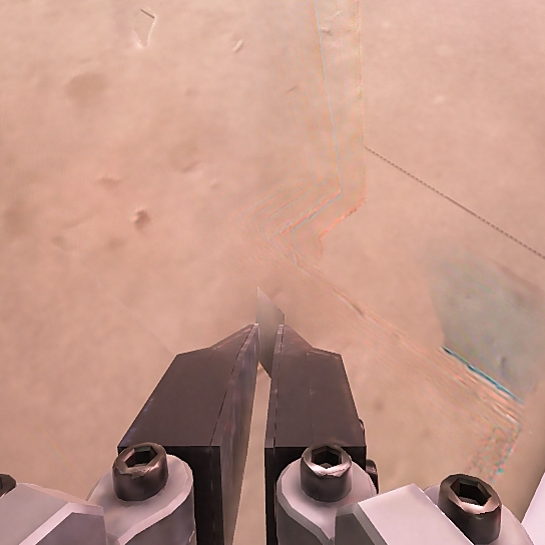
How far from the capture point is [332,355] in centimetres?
7.4

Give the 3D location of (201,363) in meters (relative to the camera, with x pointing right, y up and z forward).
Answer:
(-0.012, -0.016, 0.072)

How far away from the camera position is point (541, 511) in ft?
0.41

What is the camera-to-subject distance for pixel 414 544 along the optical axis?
0.087 feet

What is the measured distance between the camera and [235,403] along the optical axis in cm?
6.4

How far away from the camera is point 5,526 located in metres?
0.03

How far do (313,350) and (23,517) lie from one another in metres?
0.05

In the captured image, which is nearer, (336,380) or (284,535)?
(284,535)

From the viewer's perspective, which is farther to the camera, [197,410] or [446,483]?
[197,410]

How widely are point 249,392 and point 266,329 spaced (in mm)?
27

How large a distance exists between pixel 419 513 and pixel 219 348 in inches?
2.16

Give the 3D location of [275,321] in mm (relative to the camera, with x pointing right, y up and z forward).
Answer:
(1, -13, 110)

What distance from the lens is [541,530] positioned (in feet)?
0.39

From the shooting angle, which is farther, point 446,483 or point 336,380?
point 336,380

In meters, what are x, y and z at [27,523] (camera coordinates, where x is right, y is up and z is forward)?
(-0.017, -0.017, 0.029)

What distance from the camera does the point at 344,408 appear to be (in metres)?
0.06

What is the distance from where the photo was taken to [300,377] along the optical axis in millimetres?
66

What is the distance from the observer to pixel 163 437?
0.05 m
